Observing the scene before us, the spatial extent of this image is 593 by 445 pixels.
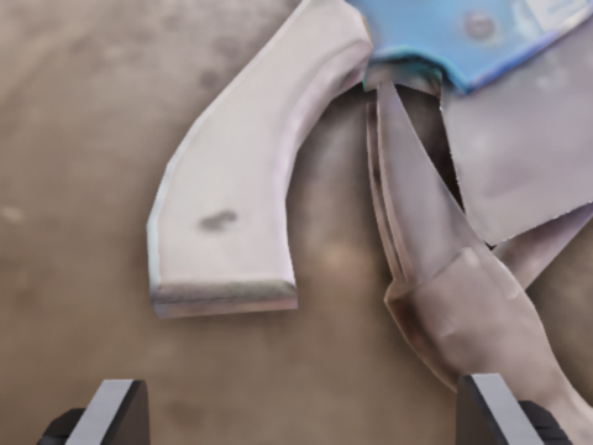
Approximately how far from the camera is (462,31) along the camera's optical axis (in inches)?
9.59

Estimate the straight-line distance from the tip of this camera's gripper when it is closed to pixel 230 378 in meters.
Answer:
0.096

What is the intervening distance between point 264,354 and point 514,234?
0.077 metres

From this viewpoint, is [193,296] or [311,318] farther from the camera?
[311,318]

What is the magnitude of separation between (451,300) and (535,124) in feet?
0.190

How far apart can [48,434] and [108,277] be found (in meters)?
0.109

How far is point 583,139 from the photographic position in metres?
0.234

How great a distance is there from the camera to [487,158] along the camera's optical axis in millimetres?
232

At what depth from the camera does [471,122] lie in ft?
0.775

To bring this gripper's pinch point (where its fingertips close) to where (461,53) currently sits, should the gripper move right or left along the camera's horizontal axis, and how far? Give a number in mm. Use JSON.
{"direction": "right", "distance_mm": 44}

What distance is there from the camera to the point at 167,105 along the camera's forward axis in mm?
252

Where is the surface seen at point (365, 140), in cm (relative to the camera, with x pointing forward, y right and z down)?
(25.5, 2.0, -2.4)

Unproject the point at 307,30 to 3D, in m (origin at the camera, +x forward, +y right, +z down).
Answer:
(0.238, 0.003, -0.052)

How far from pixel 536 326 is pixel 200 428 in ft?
0.320

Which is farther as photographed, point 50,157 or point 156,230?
point 50,157

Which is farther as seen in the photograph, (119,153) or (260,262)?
(119,153)

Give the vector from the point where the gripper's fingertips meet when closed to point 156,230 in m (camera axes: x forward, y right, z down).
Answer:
(0.061, -0.036, -0.035)

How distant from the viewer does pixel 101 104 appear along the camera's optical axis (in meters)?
0.251

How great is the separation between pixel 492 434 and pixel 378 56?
13.7 cm

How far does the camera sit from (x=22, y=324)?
0.245 m

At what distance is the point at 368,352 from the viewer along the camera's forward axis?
24.8cm

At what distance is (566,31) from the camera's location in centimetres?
24.7

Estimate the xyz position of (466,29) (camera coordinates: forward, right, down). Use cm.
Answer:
(24.4, 4.8, -5.4)

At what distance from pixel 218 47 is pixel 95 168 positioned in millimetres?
50
